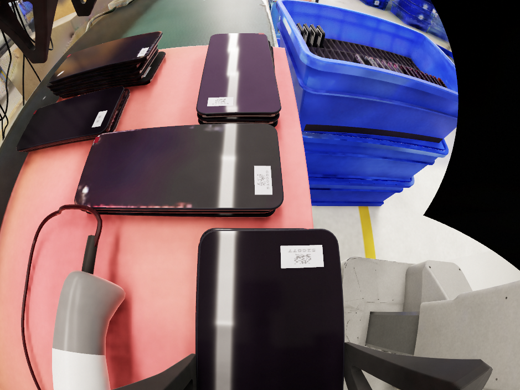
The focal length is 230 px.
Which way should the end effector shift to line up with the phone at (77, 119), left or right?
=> left
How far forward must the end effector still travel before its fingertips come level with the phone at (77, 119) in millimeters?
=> 108mm
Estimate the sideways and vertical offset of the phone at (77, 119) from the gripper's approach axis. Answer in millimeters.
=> left by 206mm / up by 175mm
